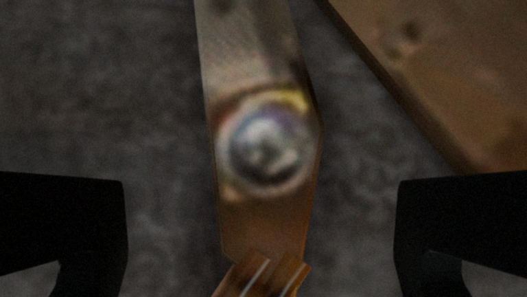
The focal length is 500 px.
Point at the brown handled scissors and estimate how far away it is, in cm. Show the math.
Location: (253, 191)
Edge pixels: (209, 150), (323, 143)
Size in the image = sqrt((323 - 209)^2 + (150 - 143)^2) = 114 px
Physical size ≈ 2.1 cm
Depth = focal length * physical size / size in the image = 500 * 2.1 / 114 = 9.2 cm
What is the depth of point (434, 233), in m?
0.066
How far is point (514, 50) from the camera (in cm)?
9.9
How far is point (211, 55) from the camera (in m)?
0.095
